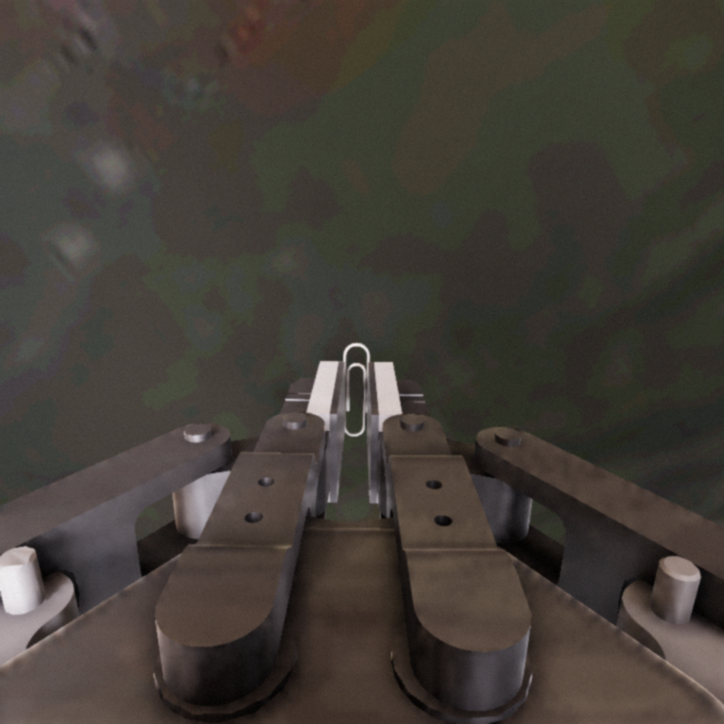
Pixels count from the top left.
The actual distance between the point at (x=381, y=488) and the silver paper clip near (x=348, y=388) is close to 5 centimetres.
Measured from the camera, the closer of the silver paper clip near (x=348, y=388) and the point at (x=218, y=580) is the point at (x=218, y=580).
The camera sees the point at (x=538, y=567) at a depth of 11 centimetres.
In terms of distance to the camera, between the point at (x=353, y=656) and the point at (x=501, y=440) the larger belongs to the point at (x=501, y=440).
Taking depth into account, the point at (x=596, y=617) and the point at (x=538, y=567) are 4 centimetres apart.
The z-distance from the camera to the point at (x=381, y=488) is 12 centimetres.
The point at (x=456, y=561) appears at a camera distance of 7 centimetres.
The distance from the camera to the point at (x=596, y=617) is 7 centimetres.
